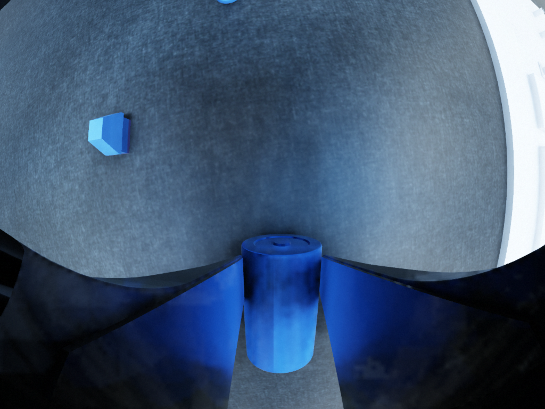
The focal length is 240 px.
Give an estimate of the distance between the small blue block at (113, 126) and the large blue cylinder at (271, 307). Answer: Just about 0.106 metres.
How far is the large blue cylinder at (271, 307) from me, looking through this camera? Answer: I'd estimate 0.082 metres.
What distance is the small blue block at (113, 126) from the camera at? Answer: About 0.089 metres.
